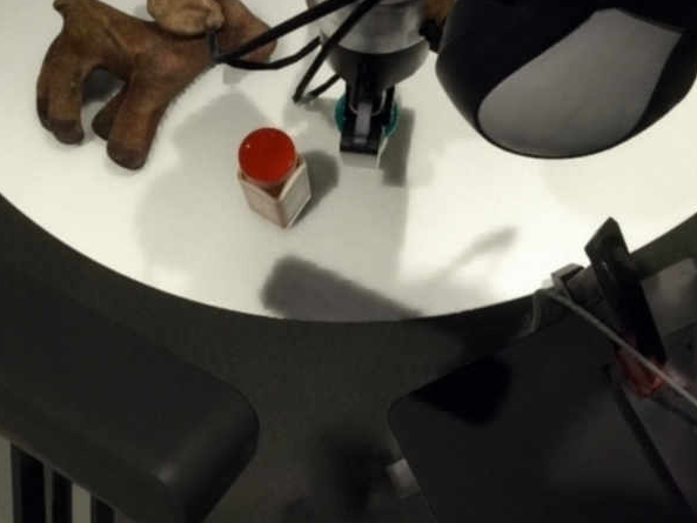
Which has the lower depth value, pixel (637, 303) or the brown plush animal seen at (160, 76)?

Going with pixel (637, 303).

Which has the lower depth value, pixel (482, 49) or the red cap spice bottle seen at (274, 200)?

Going with pixel (482, 49).

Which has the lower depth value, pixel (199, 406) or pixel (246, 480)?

Going with pixel (199, 406).

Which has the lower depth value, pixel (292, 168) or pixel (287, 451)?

Going with pixel (292, 168).

